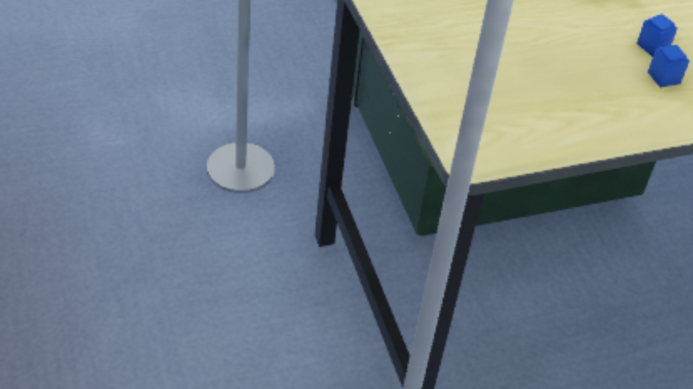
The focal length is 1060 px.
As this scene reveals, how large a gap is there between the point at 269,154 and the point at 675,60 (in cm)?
108.9

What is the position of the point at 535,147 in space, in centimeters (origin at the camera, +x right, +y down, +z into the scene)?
(22.3, -5.5, 123.9)

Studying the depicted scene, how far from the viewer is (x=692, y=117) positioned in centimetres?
130.2

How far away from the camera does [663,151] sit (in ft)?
4.123

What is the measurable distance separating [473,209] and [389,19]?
276 millimetres

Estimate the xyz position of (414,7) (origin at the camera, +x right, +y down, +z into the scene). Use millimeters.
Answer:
(92, -252, 1411)

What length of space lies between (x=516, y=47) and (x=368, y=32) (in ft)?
0.641

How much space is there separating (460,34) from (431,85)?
118mm

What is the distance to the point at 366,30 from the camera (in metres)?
1.370

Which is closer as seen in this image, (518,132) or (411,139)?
(518,132)

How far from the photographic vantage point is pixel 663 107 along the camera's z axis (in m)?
1.310

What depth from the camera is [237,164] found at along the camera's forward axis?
2.187 meters

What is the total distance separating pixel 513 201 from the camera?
2.063 m

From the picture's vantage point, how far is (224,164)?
2.202 meters

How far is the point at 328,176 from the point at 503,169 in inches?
29.95

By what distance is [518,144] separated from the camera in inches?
48.85

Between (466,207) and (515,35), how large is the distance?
9.62 inches

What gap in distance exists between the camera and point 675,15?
4.759 ft

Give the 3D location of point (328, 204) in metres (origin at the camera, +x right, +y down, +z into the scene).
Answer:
(-0.034, 0.018, 1.997)
